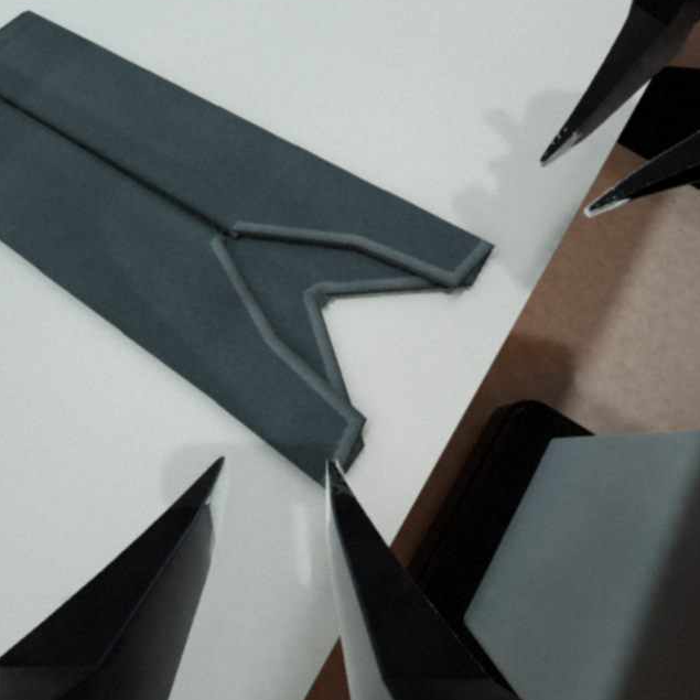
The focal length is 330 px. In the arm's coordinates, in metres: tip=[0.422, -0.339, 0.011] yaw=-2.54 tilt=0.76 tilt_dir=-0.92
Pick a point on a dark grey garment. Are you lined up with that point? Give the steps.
Dark grey garment: at (256, 270)
Going straight down, the gripper lands at: (293, 462)
Error right in the picture ≈ -0.027 m
Error up in the picture ≈ 0.111 m
Picture right, in the arm's axes = (cos(yaw), sin(yaw)) = (cos(-2.54), sin(-2.54)) = (-0.824, -0.566)
Picture up, in the arm's axes = (-sin(yaw), cos(yaw)) = (0.566, -0.824)
Move = error right × picture right + error up × picture up = -0.027 × (-0.824, -0.566) + 0.111 × (0.566, -0.824) = (0.085, -0.076) m
Goal = tip + move = (0.422, -0.339) + (0.085, -0.076) = (0.507, -0.415) m
Distance to move = √(0.085² + (-0.076)²) = 0.114 m
Lined up (within 0.02 m)? 0.114 ≥ 0.02, so no
